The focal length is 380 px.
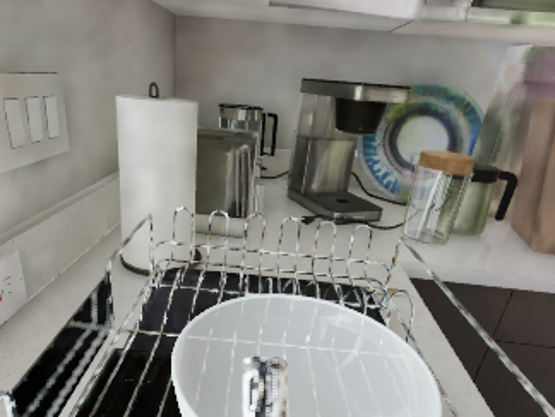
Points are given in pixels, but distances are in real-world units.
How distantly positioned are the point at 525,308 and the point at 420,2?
29.13 inches

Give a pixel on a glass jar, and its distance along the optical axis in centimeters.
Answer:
[441,193], 89.6 centimeters

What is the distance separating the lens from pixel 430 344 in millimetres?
557

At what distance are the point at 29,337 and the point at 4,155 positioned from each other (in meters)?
0.24

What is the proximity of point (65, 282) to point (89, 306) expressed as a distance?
353 mm

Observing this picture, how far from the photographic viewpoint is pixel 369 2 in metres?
0.95

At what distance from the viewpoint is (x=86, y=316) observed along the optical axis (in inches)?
11.32

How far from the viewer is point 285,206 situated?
1.11 metres

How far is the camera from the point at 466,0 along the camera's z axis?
988 mm

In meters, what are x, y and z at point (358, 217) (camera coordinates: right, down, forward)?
(0.199, 0.036, 1.030)

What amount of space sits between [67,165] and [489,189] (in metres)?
0.95

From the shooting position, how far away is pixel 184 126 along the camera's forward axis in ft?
1.97

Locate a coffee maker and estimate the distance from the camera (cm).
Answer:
(309, 184), 112.6 cm

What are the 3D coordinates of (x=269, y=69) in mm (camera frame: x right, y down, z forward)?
(-44, -437, 1328)

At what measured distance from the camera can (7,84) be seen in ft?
1.63

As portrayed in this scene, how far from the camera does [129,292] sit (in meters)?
0.58
